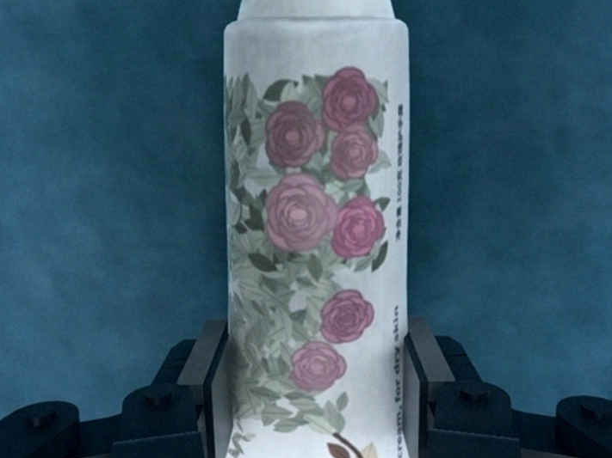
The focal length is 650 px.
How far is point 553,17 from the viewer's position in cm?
16.3

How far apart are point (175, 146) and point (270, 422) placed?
7.8 centimetres

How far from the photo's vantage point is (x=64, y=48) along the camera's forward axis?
16.8cm

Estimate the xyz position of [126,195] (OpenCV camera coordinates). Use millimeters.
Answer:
(-49, -9, 177)

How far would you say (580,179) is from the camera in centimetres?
17.3

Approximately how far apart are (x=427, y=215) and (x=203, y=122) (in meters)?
0.065

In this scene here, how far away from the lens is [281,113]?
116mm

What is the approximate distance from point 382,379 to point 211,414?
0.123 ft

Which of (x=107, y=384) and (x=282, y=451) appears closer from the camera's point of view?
(x=282, y=451)

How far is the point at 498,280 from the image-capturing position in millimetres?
180

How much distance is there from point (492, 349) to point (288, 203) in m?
0.095

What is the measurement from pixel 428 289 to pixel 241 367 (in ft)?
0.214

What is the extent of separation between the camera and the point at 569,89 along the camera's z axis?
0.549ft

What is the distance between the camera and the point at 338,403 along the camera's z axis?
13.5 cm

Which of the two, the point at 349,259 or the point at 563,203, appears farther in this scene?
the point at 563,203

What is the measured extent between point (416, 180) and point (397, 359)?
0.056 m

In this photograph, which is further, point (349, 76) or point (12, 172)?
point (12, 172)

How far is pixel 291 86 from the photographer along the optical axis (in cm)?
11.4

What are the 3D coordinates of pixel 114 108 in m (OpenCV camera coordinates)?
(-0.051, -0.032, 0.172)

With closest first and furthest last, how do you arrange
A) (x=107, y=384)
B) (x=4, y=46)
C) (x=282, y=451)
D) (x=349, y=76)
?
(x=349, y=76) < (x=282, y=451) < (x=4, y=46) < (x=107, y=384)

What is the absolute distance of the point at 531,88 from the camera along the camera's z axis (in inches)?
6.60

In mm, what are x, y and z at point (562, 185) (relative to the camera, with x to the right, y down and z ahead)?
(69, -12, 173)

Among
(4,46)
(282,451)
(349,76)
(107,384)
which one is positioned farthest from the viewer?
(107,384)
